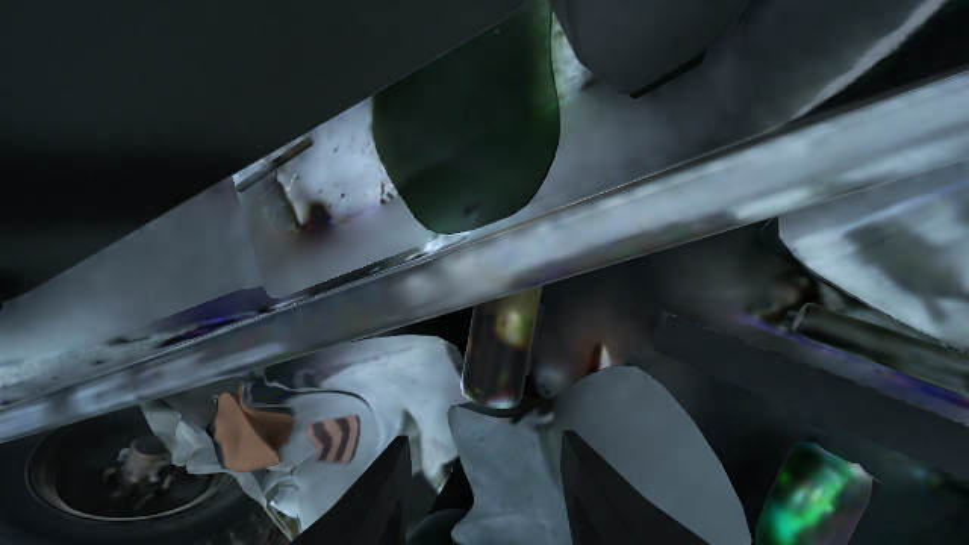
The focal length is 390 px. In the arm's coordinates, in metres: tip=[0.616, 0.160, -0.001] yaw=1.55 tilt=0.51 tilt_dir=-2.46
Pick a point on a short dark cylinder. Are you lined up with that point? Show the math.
Short dark cylinder: at (495, 353)
Going straight down, the gripper lands at: (547, 370)
Error right in the picture ≈ -0.005 m
Error up in the picture ≈ 0.021 m
Picture right, in the arm's axes = (cos(yaw), sin(yaw)) = (cos(1.55), sin(1.55)) = (0.021, 1.000)
Picture up, in the arm's axes = (-sin(yaw), cos(yaw)) = (-1.000, 0.021)
Move = error right * picture right + error up * picture up = -0.005 * (0.021, 1.000) + 0.021 * (-1.000, 0.021) = (-0.021, -0.005) m
Goal = tip + move = (0.616, 0.160) + (-0.021, -0.005) = (0.595, 0.155) m
Distance to move = sqrt((-0.021)^2 + (-0.005)^2) = 0.022 m
Lined up (within 0.02 m)? 0.022 >= 0.02, so no
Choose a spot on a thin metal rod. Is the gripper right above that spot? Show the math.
Thin metal rod: at (295, 149)
Going straight down, the gripper lands at: (547, 370)
Error right in the picture ≈ -0.152 m
Error up in the picture ≈ 0.131 m
Picture right, in the arm's axes = (cos(yaw), sin(yaw)) = (cos(1.55), sin(1.55)) = (0.021, 1.000)
Picture up, in the arm's axes = (-sin(yaw), cos(yaw)) = (-1.000, 0.021)
Move = error right * picture right + error up * picture up = -0.152 * (0.021, 1.000) + 0.131 * (-1.000, 0.021) = (-0.134, -0.149) m
Goal = tip + move = (0.616, 0.160) + (-0.134, -0.149) = (0.482, 0.011) m
Distance to move = sqrt((-0.134)^2 + (-0.149)^2) = 0.200 m
Lined up (within 0.02 m)? 0.200 >= 0.02, so no
